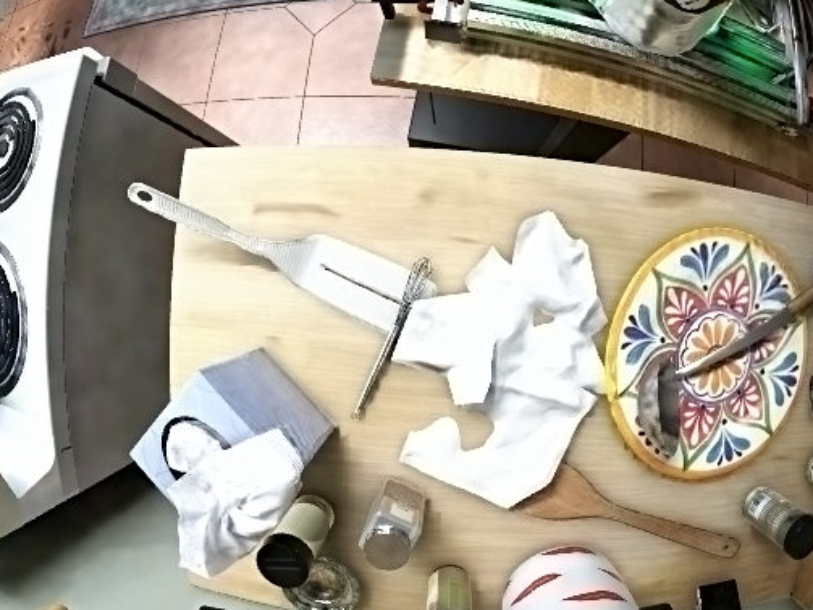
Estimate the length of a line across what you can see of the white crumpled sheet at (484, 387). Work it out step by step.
Actual span ≈ 26.9 cm
Opposite edges: (430, 475), (576, 239)
Span in pixels = √((576 − 430)² + (475 − 239)²) = 278 px
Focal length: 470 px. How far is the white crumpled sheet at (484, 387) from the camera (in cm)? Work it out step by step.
Distance = focal length × actual span / span in pixels = 470 × 26.9 / 278 = 45.5 cm
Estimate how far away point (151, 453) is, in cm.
32.5
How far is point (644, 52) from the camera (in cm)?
43.5
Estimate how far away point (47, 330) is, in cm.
46.3
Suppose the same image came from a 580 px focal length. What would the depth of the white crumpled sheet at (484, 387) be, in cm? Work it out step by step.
Distance = focal length × actual span / span in pixels = 580 × 26.9 / 278 = 56.1 cm
